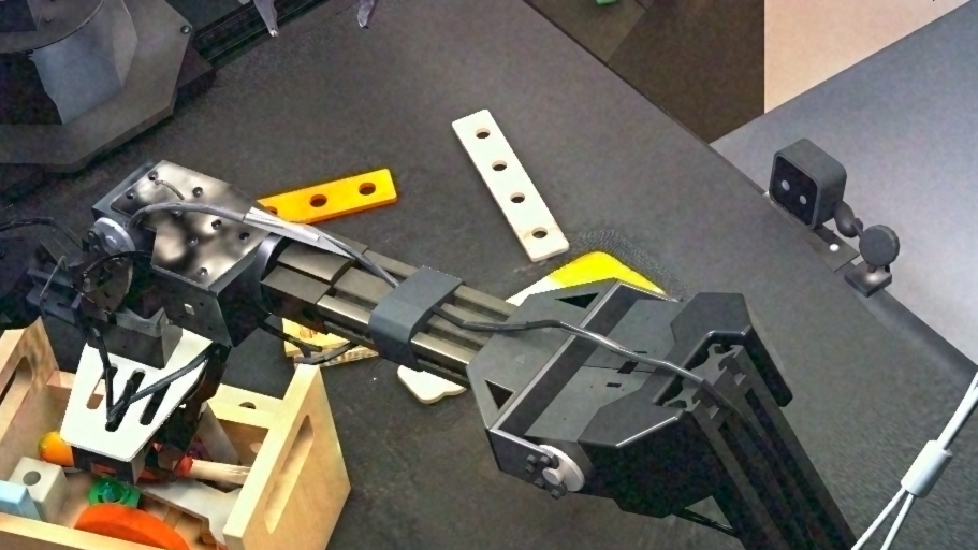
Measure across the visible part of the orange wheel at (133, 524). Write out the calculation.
Physical span ~ 6.2 cm
Opposite edges: (81, 513), (180, 535)
Apparent span = sqrt((180 - 81)**2 + (535 - 513)**2) = 101 px
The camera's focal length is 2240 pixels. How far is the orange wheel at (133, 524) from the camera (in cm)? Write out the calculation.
Distance from the camera = focal length * physical span / apparent span = 2240 * 6.2 / 101 = 137.5 cm
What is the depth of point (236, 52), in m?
1.712
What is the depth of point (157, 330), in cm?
119.9
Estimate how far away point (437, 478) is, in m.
1.431
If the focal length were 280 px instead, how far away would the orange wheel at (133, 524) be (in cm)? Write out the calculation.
Distance from the camera = focal length * physical span / apparent span = 280 * 6.2 / 101 = 17.2 cm
